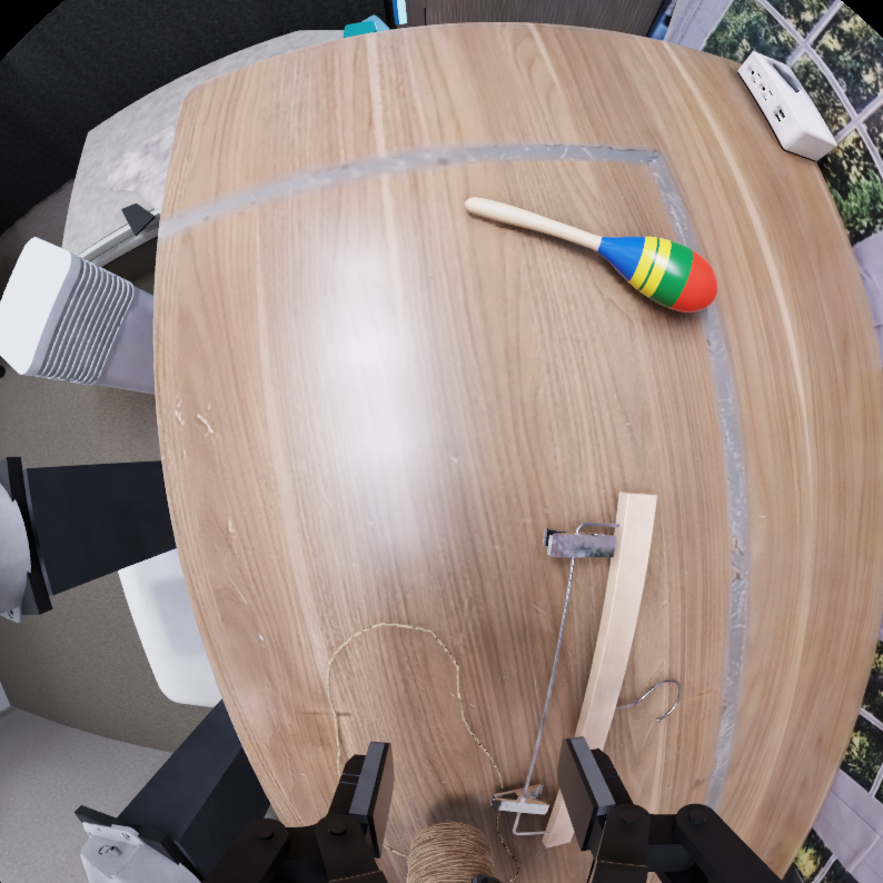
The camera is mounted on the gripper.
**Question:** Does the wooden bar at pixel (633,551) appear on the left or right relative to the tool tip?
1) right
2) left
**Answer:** 1) right

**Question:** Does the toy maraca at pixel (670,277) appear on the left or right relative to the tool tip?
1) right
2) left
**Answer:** 1) right

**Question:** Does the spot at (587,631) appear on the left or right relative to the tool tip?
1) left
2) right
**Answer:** 2) right

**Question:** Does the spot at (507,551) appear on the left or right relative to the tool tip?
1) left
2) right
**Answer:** 2) right

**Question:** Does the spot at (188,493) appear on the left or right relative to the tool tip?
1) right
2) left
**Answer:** 2) left

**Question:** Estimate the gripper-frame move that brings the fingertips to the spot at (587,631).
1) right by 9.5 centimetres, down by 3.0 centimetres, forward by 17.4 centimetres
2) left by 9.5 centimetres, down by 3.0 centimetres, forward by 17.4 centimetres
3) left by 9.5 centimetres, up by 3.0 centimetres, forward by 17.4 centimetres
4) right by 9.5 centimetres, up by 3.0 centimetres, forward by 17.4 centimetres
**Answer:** 1) right by 9.5 centimetres, down by 3.0 centimetres, forward by 17.4 centimetres

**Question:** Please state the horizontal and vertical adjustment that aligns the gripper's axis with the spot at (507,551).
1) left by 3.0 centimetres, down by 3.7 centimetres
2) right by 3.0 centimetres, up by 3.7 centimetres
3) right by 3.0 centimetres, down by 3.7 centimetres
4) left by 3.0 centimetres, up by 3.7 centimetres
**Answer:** 2) right by 3.0 centimetres, up by 3.7 centimetres

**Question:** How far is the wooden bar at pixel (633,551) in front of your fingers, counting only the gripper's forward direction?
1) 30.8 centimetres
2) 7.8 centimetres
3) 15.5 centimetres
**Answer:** 3) 15.5 centimetres

